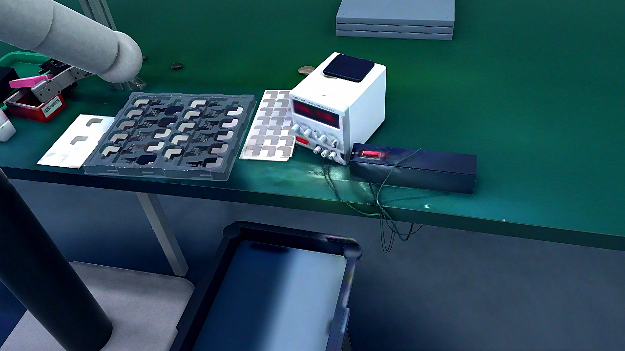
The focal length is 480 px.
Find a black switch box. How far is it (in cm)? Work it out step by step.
Position in the image: (437, 172)
Edges: (396, 165), (476, 175)
Span in pixels = √((476 - 396)² + (175 - 165)²) = 81 px
Physical span ≈ 15.1 cm
Distance from the camera = focal length · physical span / span in pixels = 480 · 15.1 / 81 = 89.5 cm
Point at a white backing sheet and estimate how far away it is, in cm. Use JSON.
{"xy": [57, 155], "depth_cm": 114.0}
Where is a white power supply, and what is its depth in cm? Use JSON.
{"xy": [317, 118], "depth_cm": 99.5}
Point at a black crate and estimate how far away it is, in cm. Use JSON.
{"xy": [207, 295], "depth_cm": 97.8}
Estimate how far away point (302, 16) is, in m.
1.556
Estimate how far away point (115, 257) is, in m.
1.866
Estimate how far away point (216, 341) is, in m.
0.934
